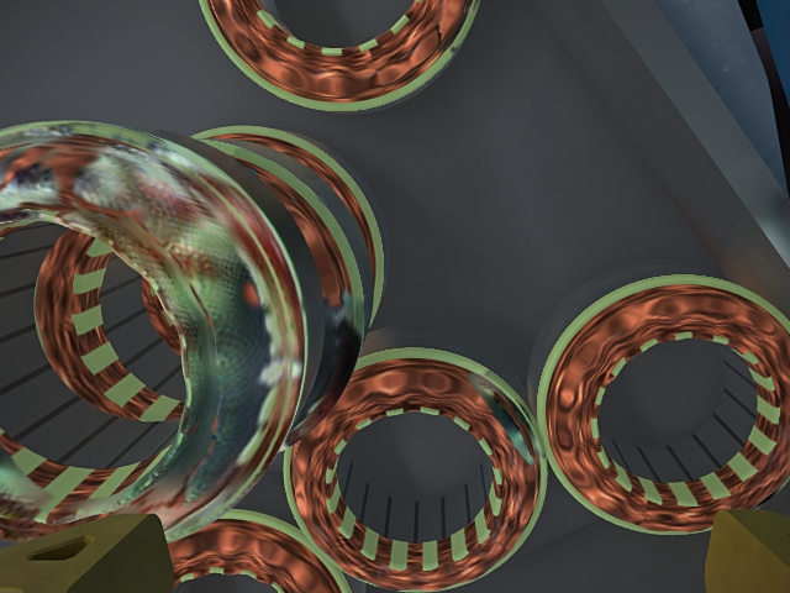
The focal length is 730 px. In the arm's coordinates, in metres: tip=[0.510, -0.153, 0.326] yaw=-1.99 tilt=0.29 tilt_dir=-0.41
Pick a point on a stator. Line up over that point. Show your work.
Stator: pixel (247, 29)
Spot straight below the gripper: (434, 262)
Gap right in the image ~ -0.066 m
Gap up in the image ~ 0.097 m
Image right, in the arm's axes = (cos(yaw), sin(yaw)) = (cos(-1.99), sin(-1.99)) = (-0.407, -0.913)
Image up, in the arm's axes = (-sin(yaw), cos(yaw)) = (0.913, -0.407)
Move = gap right * image right + gap up * image up = -0.066 * (-0.407, -0.913) + 0.097 * (0.913, -0.407) = (0.115, 0.021) m
Goal = tip + move = (0.510, -0.153) + (0.115, 0.021) = (0.625, -0.132) m
Distance to move = sqrt(0.115**2 + 0.021**2) = 0.117 m
Lined up to begin with (within 0.02 m)? 0.117 >= 0.02, so no
